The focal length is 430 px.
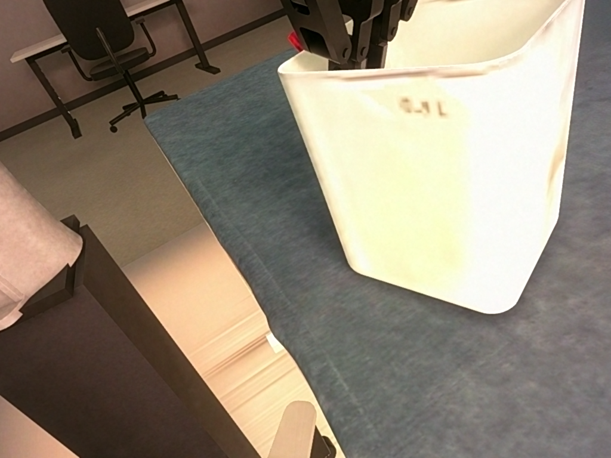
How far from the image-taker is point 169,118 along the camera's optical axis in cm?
80.9

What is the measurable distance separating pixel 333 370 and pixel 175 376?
404 mm

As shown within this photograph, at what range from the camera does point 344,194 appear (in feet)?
0.89

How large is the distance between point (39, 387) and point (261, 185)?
33.4 cm

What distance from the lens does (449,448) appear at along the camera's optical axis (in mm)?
213

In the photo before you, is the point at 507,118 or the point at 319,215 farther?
the point at 319,215

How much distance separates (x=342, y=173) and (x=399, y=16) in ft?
0.32

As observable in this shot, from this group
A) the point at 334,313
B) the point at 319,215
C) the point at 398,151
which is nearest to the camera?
the point at 398,151

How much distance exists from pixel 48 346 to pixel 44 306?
66mm

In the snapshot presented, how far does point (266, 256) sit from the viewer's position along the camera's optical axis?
15.07 inches

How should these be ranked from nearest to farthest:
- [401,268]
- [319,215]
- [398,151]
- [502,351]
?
1. [398,151]
2. [502,351]
3. [401,268]
4. [319,215]

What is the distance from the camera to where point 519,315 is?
261 millimetres

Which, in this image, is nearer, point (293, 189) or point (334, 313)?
point (334, 313)

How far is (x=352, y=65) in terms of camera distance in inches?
9.65

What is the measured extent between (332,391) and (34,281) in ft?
1.11

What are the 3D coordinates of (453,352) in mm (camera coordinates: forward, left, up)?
(254, -88, -74)

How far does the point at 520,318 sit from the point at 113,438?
52.4 centimetres

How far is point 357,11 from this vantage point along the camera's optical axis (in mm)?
219

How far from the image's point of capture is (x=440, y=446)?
0.706ft

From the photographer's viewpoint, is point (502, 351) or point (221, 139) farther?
point (221, 139)

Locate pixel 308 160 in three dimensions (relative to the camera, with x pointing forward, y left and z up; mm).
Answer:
(505, -4, 81)

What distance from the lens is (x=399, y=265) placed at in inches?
11.10

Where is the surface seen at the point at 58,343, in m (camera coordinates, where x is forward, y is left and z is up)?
(0.460, 0.266, -0.124)
